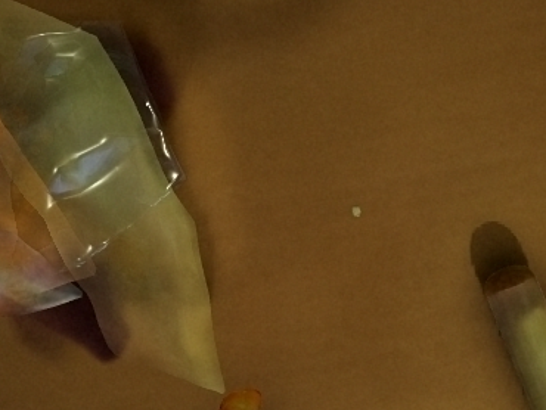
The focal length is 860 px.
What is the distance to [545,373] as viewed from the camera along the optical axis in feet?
0.64

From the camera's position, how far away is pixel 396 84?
0.19 metres

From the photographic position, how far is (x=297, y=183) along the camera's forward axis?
0.20 metres

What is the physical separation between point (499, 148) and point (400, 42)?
1.30 inches

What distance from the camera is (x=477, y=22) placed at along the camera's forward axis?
0.607 feet

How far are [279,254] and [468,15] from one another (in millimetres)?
68

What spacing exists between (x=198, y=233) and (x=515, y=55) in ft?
0.27

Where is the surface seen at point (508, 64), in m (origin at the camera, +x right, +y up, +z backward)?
(0.052, 0.031, -0.187)

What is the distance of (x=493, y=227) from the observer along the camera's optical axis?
19.7 cm

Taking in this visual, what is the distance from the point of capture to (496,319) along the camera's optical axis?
0.20 m

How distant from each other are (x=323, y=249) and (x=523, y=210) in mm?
46

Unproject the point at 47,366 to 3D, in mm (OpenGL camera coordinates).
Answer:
(-53, -38, -207)

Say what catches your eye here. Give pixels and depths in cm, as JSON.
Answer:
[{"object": "clear plastic bag", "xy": [81, 183], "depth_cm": 16.4}]

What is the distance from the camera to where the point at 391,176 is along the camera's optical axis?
194mm

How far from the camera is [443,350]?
0.671 ft
